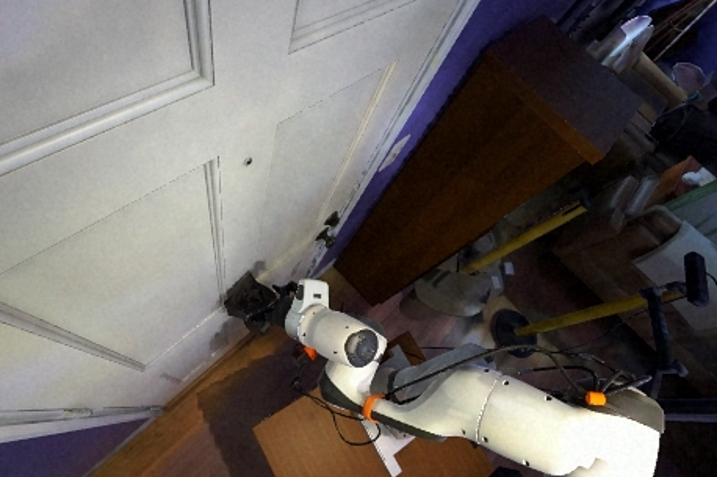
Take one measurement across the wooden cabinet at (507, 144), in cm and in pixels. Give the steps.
Physical size ≈ 145.6 cm
Endpoints: (368, 303), (589, 53)
Size in the image = sqrt((589 - 368)^2 + (303 - 53)^2) = 334 px
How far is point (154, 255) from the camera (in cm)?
48.3
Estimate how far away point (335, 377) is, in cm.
62.0
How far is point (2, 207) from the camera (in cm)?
24.7
